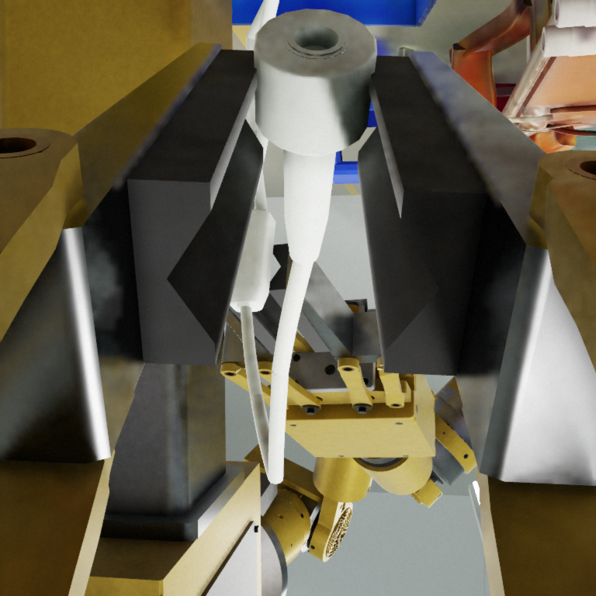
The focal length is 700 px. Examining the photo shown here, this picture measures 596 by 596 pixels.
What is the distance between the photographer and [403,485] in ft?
1.75

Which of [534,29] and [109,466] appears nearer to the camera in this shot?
[109,466]

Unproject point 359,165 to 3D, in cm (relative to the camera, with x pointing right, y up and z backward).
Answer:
(1.1, 2.3, -12.5)

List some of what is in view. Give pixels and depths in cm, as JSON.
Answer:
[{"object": "white cable", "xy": [292, 302], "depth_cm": 15.5}, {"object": "white big plug", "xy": [329, 60], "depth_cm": 10.4}]

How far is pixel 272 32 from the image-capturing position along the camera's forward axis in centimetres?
10.8

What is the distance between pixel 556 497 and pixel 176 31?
0.53 metres

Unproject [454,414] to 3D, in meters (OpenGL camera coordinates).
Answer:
(0.131, -0.097, -0.590)

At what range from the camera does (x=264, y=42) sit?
10.7 cm

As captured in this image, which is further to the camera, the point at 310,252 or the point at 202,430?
the point at 202,430

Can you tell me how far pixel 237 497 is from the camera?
0.67m

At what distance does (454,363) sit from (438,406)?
547mm

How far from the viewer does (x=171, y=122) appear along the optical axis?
0.08m

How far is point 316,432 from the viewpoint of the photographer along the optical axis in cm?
42.3

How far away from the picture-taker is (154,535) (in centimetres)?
53.5

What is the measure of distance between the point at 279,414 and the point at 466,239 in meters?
0.12

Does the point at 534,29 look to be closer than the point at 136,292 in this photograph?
No

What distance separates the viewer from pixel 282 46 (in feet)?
0.35
